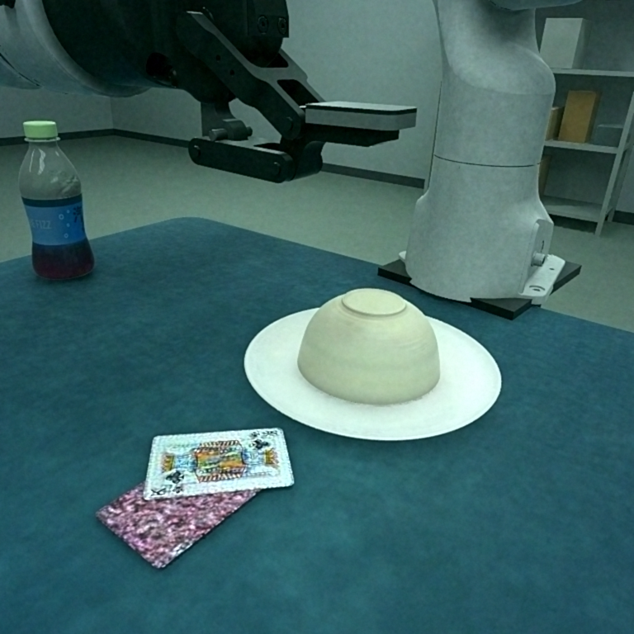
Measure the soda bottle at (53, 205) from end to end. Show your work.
Real span ≈ 14.6 cm
Opposite edges: (41, 138), (66, 278)
Apparent span = √((66 - 41)² + (278 - 138)²) = 142 px
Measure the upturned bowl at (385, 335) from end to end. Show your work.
Real span ≈ 10.6 cm
Opposite edges: (299, 346), (438, 346)
Apparent span = 438 - 299 = 139 px
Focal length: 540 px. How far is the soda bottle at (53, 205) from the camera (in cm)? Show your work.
Depth = focal length · real span / apparent span = 540 · 14.6 / 142 = 55.5 cm
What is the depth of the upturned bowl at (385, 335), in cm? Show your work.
Depth = focal length · real span / apparent span = 540 · 10.6 / 139 = 41.2 cm
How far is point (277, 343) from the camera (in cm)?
46.0
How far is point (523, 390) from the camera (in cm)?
43.0
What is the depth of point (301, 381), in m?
0.412
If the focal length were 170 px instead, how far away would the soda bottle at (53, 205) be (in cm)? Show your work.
Depth = focal length · real span / apparent span = 170 · 14.6 / 142 = 17.5 cm
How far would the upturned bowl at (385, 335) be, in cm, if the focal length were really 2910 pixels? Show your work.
Depth = focal length · real span / apparent span = 2910 · 10.6 / 139 = 221.9 cm
